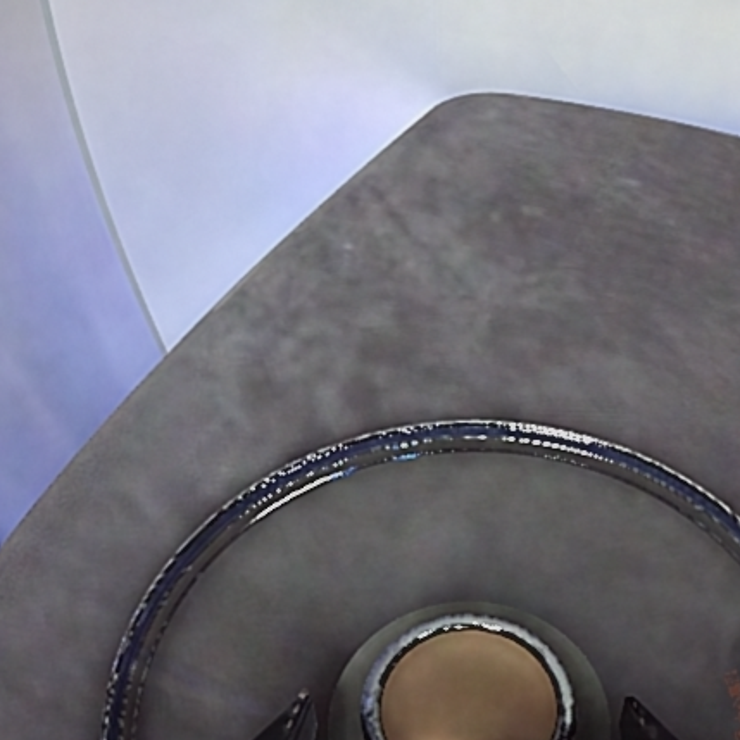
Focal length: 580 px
| the surface at (530, 235) camera range | 323mm |
| depth of the surface at (351, 259) | 325mm |
| deeper of the surface at (554, 711) and the surface at (16, 708) | the surface at (16, 708) |
| the surface at (242, 266)–the surface at (119, 159) distance | 278mm |
